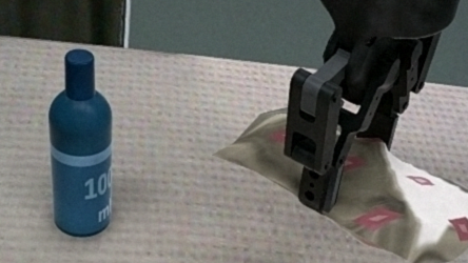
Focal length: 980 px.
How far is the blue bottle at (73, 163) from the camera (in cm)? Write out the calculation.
Actual size ≈ 4.2 cm
Edges: (50, 163), (111, 163)
Size in the image = 111 − 50 = 61 px
Depth = focal length × actual size ÷ size in the image = 980 × 4.2 ÷ 61 = 67.5 cm
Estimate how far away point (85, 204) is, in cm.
69.4
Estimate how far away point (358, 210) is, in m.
0.568
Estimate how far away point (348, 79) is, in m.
0.508
